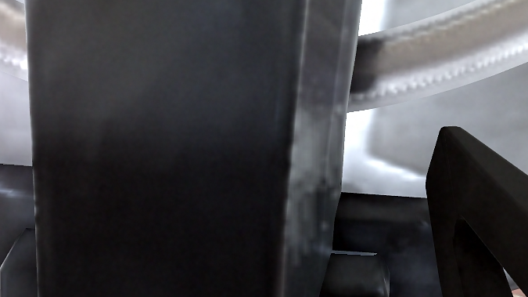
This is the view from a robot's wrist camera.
Point (x=518, y=66), left or right of the fingertips, and how much?
a) 6.2 cm to the left
b) 6.2 cm to the right
Answer:
b) 6.2 cm to the right
In the approach direction, what's the distance between the fingertips and point (x=518, y=66)?
a) 11.9 cm
b) 6.8 cm
c) 2.2 cm
d) 3.9 cm
Answer:
c) 2.2 cm
